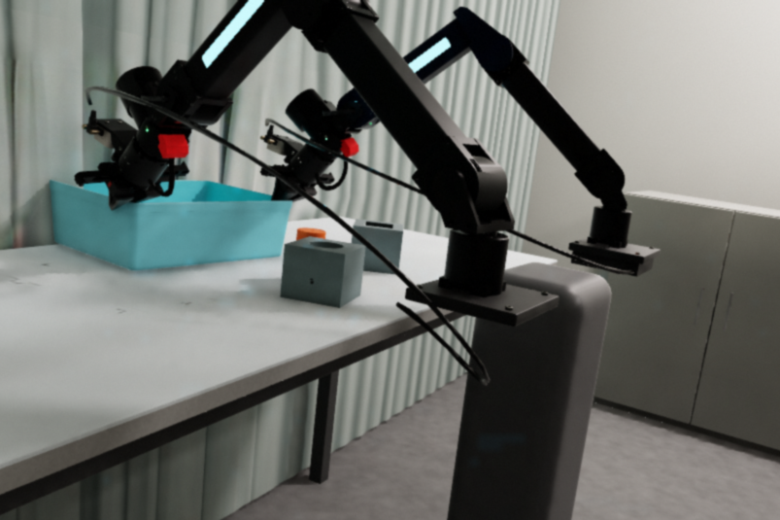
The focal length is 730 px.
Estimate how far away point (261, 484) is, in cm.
190.0
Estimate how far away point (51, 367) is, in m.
0.70
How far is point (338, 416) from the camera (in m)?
2.19
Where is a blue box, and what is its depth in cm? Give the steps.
Pixel: (186, 219)
Edge pixels: (53, 225), (286, 225)
Span in the image = 286 - 53 = 233 px
Real span: about 37.7 cm
Depth = focal length * real span / span in the image = 730 * 37.7 / 233 = 118.1 cm
